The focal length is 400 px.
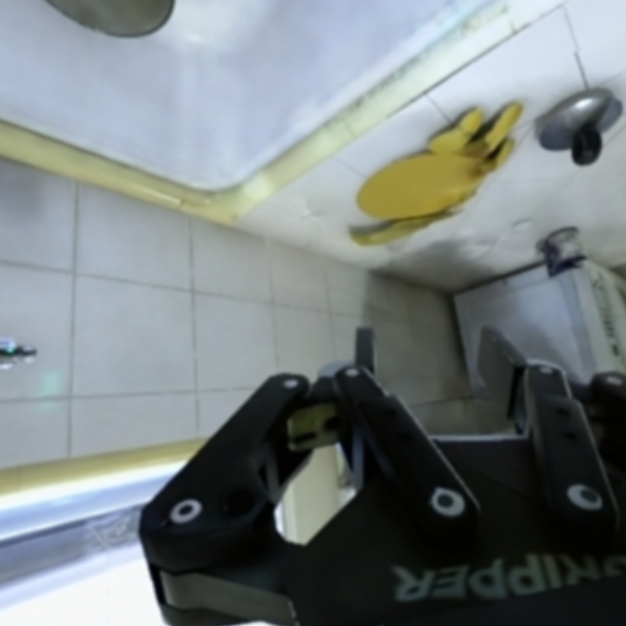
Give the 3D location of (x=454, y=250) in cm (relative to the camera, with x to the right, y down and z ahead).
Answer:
(25.3, -10.8, 66.3)

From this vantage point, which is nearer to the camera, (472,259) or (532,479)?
(532,479)

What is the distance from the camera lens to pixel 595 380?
10.8cm

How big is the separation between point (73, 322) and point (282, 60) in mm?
315

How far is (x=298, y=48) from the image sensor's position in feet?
1.289

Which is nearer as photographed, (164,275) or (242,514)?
(242,514)

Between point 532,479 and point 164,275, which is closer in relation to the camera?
point 532,479

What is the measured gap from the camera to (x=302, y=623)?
6.1 centimetres

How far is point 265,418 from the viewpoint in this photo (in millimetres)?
104

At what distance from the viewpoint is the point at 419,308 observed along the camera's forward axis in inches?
32.17

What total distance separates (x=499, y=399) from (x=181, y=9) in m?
0.493

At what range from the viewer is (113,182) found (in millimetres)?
429

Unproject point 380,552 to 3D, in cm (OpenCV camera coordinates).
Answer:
(1.2, 4.2, 6.8)

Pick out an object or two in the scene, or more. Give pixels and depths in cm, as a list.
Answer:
- kettle lid [583, 115]: 32.5 cm

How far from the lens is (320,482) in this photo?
1.723 ft

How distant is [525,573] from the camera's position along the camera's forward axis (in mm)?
61

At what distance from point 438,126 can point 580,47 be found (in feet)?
0.407

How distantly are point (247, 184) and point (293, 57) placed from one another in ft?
0.445
